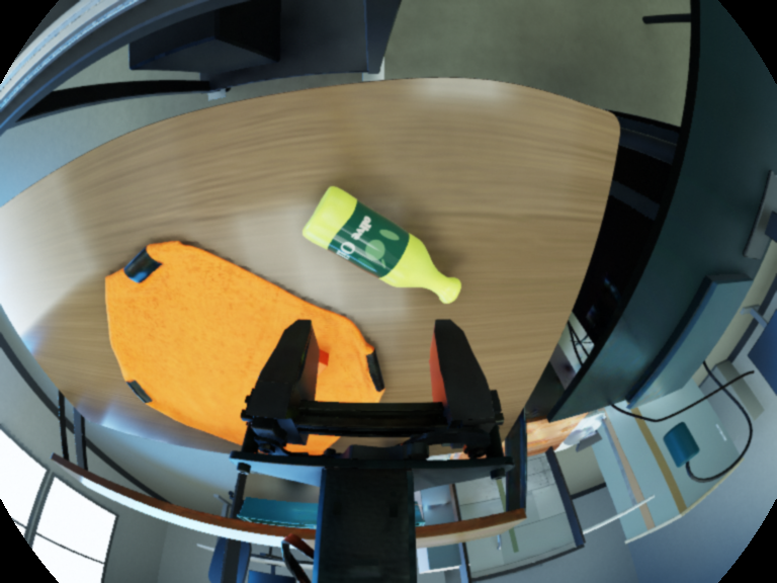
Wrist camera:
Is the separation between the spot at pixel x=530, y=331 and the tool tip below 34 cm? Yes
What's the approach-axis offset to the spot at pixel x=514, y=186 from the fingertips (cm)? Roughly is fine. 9 cm
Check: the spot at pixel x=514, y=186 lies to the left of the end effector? No
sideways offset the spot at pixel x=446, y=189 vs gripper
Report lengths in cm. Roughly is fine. Right by 4 cm
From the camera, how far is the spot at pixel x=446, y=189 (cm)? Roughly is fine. 18 cm
